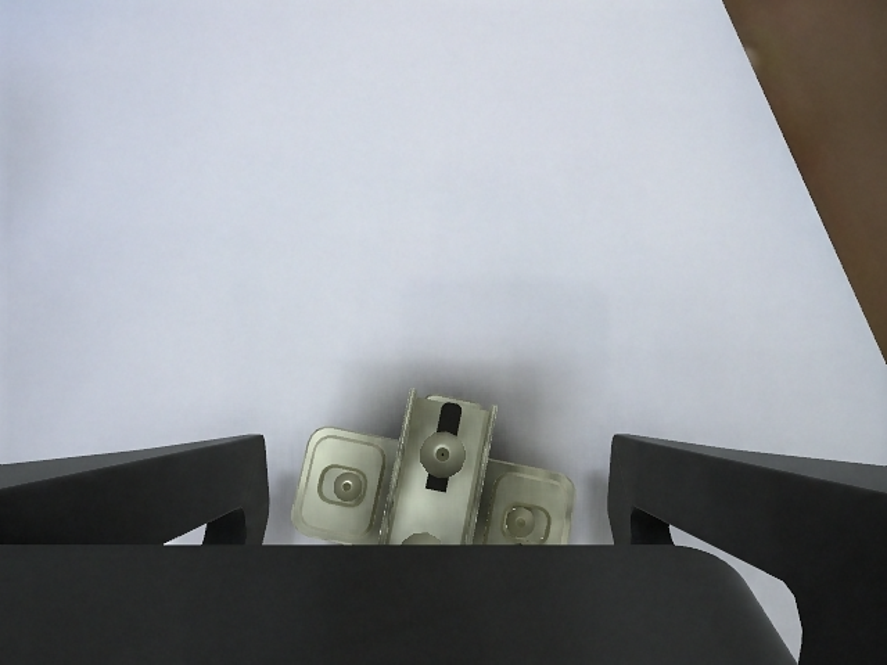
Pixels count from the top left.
The gripper's remaining advance to be level with point 89,194 is 5 cm.
The lateral correction needed for point 89,194 is to the left.
In the left-right direction, point 740,54 is displaced from the claw by 7 cm to the right.
Before approaching point 36,13, the arm must first move 9 cm to the left and 8 cm up.
Measured along the approach axis, the fingertips are short of point 36,13 by 7 cm.
To line the gripper up with point 740,54 in its own frame, it must move 7 cm up.
